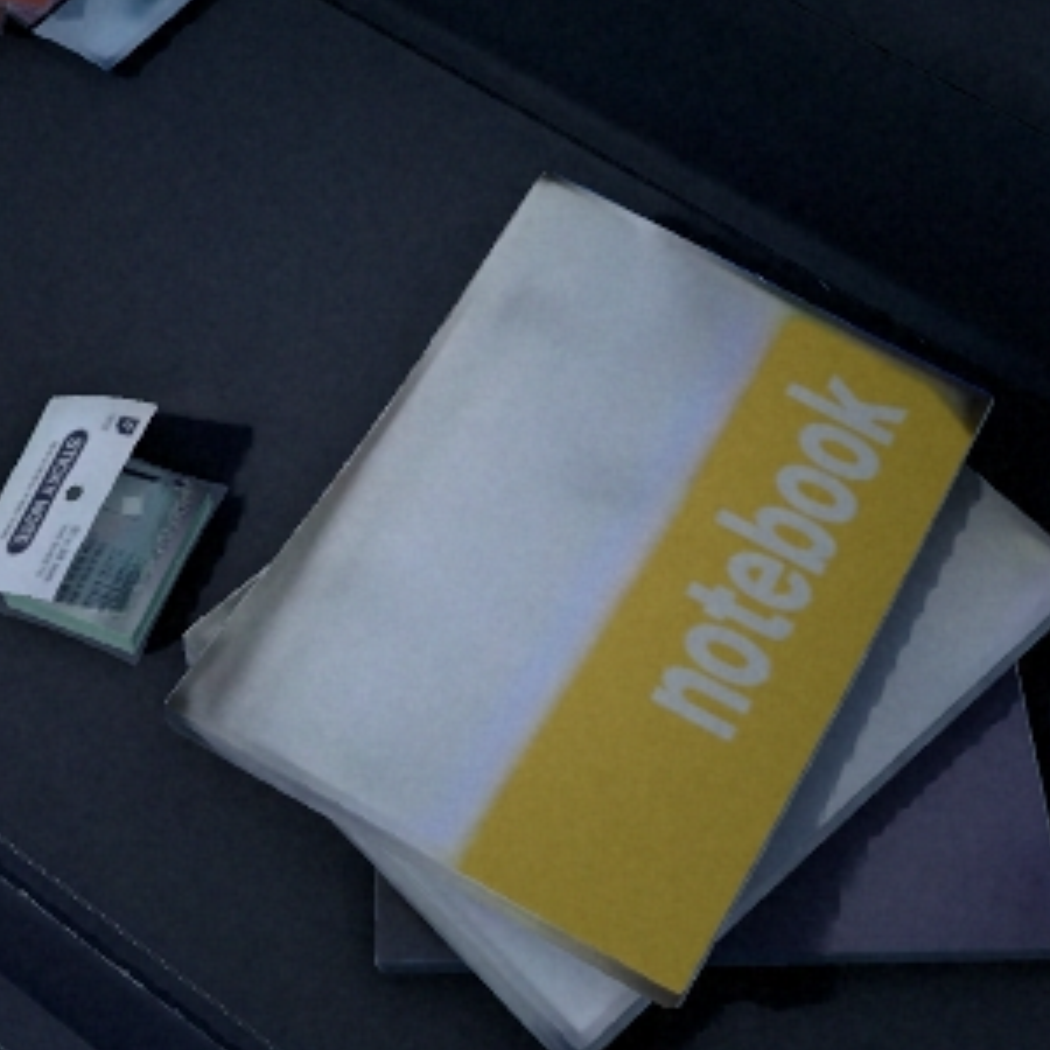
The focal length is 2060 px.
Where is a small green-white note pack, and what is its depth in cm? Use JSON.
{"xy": [117, 519], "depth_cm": 57.7}
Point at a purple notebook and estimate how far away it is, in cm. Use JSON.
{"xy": [925, 848], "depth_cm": 53.4}
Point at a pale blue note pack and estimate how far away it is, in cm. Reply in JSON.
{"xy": [124, 8], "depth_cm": 68.9}
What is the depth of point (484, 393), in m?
0.571
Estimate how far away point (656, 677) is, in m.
0.526
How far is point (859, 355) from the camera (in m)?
0.584
